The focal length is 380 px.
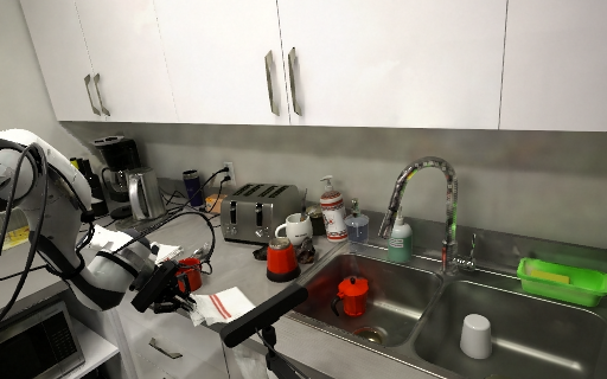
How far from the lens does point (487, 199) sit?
117.8 cm

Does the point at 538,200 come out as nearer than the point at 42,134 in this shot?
Yes

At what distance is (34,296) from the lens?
4.335 ft

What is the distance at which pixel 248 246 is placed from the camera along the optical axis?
1486 mm

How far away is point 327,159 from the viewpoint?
58.57 inches

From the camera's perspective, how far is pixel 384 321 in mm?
1264

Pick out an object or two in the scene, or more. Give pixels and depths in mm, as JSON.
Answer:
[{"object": "white mug", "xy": [292, 226], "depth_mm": 1382}, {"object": "silver toaster", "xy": [253, 223], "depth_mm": 1449}, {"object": "cabinet door", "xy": [135, 70], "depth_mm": 1449}, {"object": "drawer", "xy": [139, 339], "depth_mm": 1534}]

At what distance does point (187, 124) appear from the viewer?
1.934 metres

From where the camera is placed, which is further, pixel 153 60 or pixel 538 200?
pixel 153 60

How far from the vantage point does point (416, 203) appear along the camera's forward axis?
4.343 feet

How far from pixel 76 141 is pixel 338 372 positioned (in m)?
1.970

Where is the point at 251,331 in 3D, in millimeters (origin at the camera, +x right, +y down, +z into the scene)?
(-91, 251, 671)

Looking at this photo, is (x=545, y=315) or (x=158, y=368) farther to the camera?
(x=158, y=368)

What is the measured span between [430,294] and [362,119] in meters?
0.632

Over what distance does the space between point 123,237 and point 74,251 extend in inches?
5.27

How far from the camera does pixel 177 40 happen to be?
1.258 m

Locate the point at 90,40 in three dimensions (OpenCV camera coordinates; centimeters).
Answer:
(-88.1, -61.6, 156.7)

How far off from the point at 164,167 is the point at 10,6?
1.031 meters
